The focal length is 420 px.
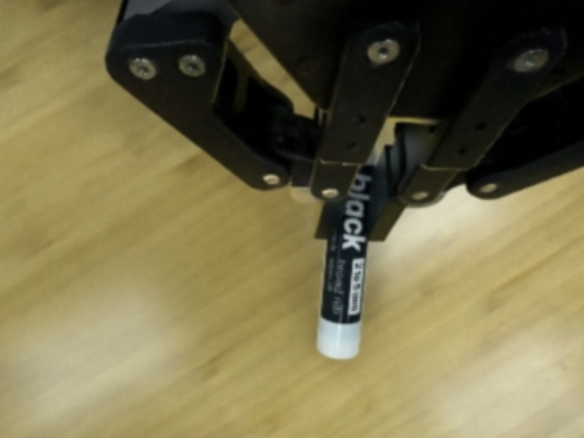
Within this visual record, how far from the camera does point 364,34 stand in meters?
0.072

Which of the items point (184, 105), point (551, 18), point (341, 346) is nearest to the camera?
point (551, 18)

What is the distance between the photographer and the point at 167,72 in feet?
0.280

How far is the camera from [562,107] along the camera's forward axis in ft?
0.373

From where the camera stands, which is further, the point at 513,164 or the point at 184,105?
the point at 513,164

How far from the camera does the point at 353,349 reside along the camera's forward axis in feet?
0.579

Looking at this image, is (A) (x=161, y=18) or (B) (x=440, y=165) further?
(B) (x=440, y=165)

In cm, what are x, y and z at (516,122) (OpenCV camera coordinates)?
(6.5, -2.8, 12.7)

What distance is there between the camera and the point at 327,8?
2.94 inches

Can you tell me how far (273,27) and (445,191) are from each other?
0.083 meters

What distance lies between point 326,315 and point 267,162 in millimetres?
84

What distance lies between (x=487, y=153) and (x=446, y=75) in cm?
4.4

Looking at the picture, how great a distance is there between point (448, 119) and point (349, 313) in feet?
0.323

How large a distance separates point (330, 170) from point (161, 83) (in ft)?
0.162

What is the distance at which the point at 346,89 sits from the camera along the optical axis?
0.273 feet

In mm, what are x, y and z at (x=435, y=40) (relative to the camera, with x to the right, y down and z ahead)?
(26, -33, 80)

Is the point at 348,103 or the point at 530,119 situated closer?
the point at 348,103

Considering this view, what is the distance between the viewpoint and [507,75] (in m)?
0.079

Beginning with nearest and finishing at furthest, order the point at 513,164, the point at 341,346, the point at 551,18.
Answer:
the point at 551,18
the point at 513,164
the point at 341,346

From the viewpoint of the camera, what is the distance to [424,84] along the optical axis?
0.298ft

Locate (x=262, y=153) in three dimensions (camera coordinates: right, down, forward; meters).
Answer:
(-0.008, -0.017, 0.113)

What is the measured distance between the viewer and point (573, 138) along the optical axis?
4.17 inches

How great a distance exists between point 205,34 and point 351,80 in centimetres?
2.8
